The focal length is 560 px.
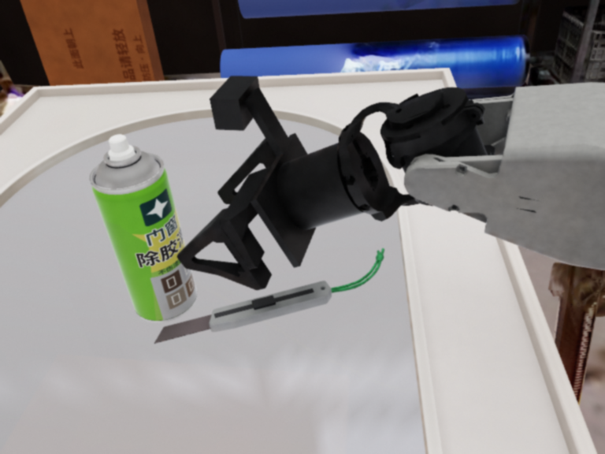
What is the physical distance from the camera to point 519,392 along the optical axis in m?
0.46

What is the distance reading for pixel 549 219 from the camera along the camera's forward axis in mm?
344

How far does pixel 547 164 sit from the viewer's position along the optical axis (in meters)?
0.32

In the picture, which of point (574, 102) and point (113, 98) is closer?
point (574, 102)

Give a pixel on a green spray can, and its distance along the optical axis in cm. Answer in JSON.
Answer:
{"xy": [153, 286], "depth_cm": 52.4}

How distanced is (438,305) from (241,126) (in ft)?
0.88

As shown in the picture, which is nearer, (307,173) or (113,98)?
(307,173)

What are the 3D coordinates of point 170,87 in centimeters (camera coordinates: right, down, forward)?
(-23.8, -25.1, 100.8)

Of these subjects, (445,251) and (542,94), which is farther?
(445,251)

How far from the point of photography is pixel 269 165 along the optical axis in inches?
19.66

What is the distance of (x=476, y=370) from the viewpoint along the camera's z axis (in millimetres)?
476

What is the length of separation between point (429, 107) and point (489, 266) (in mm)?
270

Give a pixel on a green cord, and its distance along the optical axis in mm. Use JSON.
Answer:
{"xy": [335, 289], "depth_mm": 563}

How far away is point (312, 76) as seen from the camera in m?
0.98

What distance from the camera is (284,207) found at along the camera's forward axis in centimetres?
42.7

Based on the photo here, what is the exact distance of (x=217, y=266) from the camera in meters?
0.45

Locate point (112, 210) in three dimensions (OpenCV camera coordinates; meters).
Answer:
(-0.161, -0.014, 0.474)

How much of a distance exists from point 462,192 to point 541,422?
0.21 metres

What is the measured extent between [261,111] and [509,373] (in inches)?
11.72
